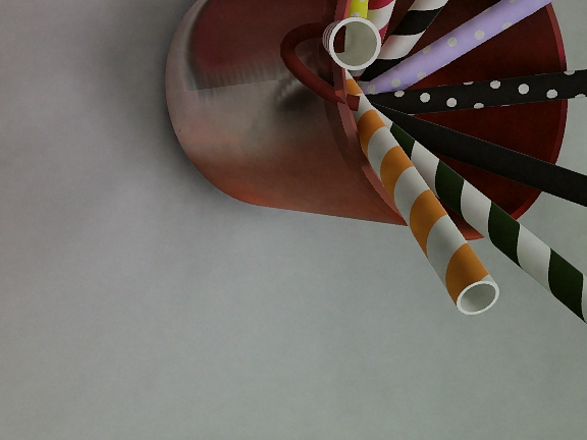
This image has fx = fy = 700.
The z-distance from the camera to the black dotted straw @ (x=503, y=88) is 0.236 m.
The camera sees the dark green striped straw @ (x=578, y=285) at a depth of 0.178 m.
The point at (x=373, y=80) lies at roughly 0.254 m from the camera.
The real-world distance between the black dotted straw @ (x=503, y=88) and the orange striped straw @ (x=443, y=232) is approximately 0.103 m.
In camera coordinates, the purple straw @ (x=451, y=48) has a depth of 0.242 m.
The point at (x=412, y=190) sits 0.166 m from the camera.
